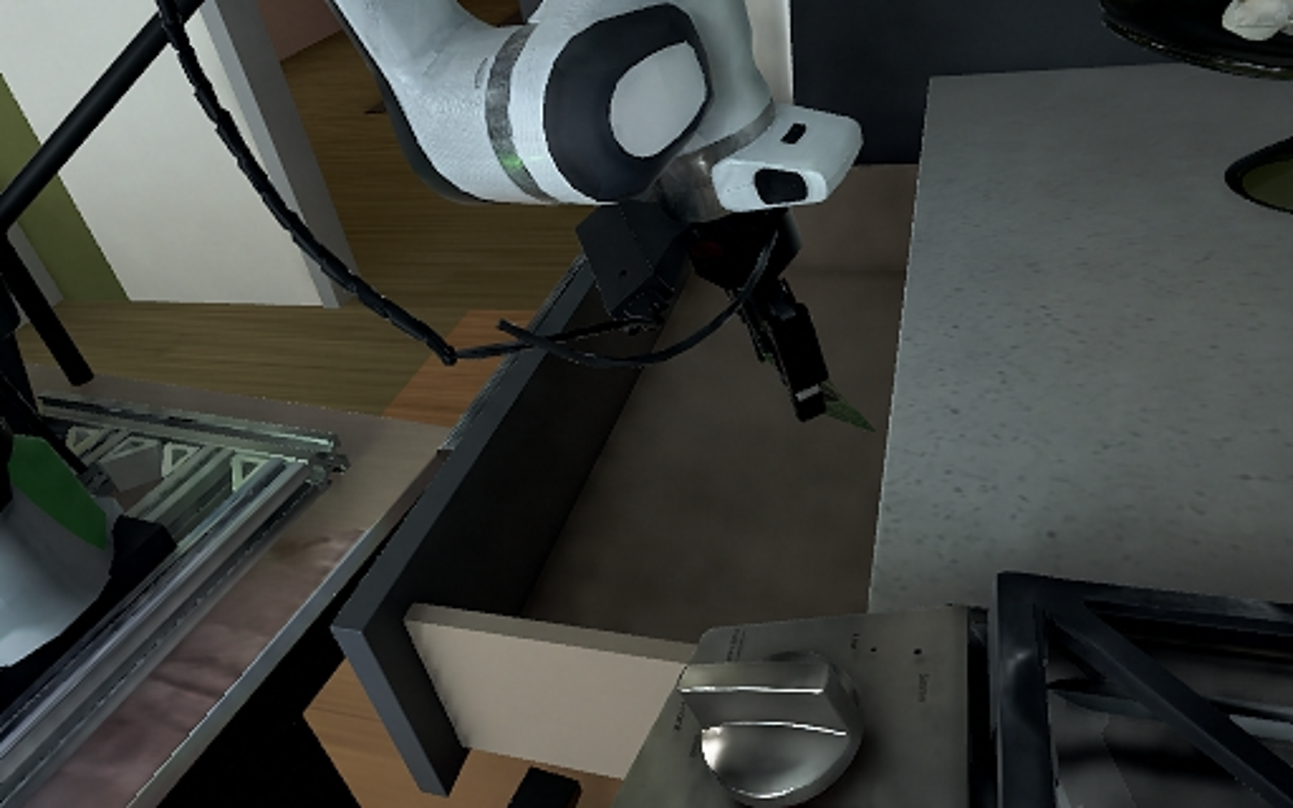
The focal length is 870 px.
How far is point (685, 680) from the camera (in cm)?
28.2
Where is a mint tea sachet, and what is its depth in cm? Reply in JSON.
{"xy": [834, 405], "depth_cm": 65.7}
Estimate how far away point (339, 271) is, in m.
0.390
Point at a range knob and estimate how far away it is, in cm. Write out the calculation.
Position in the image: (809, 746)
Endpoints: (702, 742), (863, 718)
Span in pixels = sqrt((863 - 702)**2 + (742 - 718)**2) = 163 px
Real span ~ 5.3 cm
Depth = focal length * real span / span in pixels = 870 * 5.3 / 163 = 28.3 cm
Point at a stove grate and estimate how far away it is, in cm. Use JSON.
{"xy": [1016, 632], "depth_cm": 26.8}
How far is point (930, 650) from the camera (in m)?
0.284
